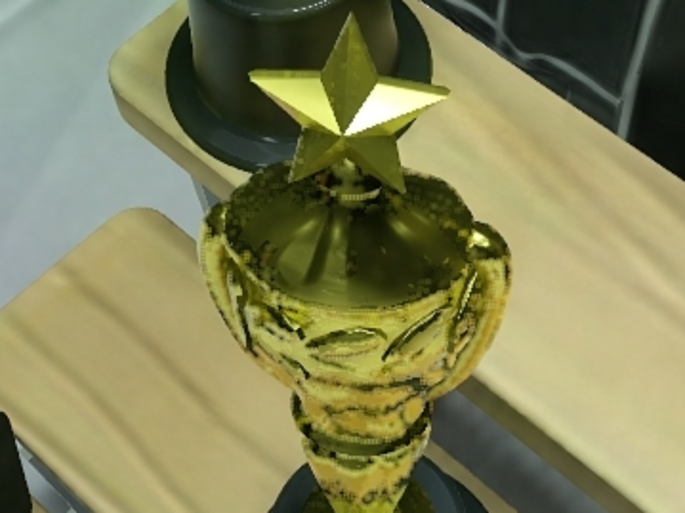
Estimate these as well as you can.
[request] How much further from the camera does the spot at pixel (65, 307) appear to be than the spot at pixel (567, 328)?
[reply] about 0.058 m
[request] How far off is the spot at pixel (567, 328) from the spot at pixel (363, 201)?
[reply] about 0.093 m
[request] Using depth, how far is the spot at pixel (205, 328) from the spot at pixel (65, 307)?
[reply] about 0.030 m
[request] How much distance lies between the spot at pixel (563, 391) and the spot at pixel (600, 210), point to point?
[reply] about 0.036 m
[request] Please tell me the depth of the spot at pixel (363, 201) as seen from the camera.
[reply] about 0.109 m
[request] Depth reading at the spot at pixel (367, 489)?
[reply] about 0.154 m
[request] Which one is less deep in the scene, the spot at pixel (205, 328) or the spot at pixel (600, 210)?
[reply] the spot at pixel (600, 210)
